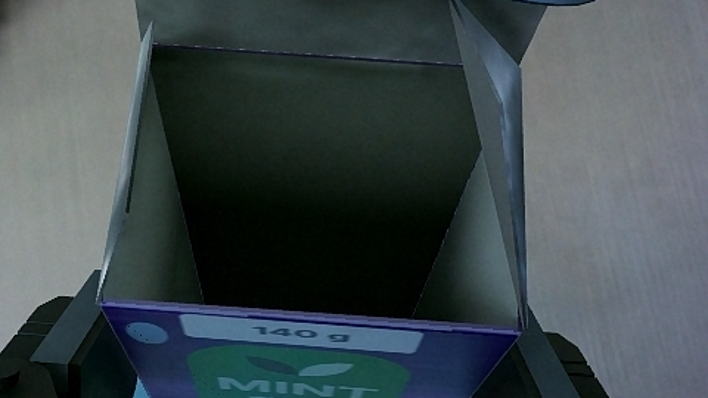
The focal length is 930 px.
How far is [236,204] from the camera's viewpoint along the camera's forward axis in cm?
18.6

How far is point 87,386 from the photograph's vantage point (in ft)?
0.396

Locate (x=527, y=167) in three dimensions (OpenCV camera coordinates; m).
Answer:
(0.082, -0.015, 0.444)

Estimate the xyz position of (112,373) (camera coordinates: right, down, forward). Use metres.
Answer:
(-0.036, 0.026, 0.136)

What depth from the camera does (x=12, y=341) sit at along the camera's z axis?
129 millimetres

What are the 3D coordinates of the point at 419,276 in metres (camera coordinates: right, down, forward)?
(0.015, 0.018, 0.217)

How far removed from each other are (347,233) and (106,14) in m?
0.316

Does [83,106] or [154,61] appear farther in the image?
[83,106]

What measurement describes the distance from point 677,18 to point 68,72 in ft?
0.984

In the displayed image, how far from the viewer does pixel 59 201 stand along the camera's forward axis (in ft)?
1.465

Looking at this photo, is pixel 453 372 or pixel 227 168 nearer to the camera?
pixel 453 372

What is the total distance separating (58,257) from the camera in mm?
440

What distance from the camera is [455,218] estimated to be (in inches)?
7.27

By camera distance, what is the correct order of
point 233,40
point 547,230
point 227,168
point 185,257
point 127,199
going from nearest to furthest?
point 127,199, point 233,40, point 227,168, point 185,257, point 547,230

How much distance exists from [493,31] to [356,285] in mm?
105

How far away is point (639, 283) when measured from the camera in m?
0.430

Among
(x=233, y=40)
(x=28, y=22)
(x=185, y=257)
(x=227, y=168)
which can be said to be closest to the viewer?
(x=233, y=40)

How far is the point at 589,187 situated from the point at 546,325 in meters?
0.068

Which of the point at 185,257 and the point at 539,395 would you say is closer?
the point at 539,395

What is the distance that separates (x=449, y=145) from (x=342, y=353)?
0.046 metres

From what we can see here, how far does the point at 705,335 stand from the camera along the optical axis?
1.390 ft

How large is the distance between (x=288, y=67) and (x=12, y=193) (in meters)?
0.345

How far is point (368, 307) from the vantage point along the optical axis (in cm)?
23.9
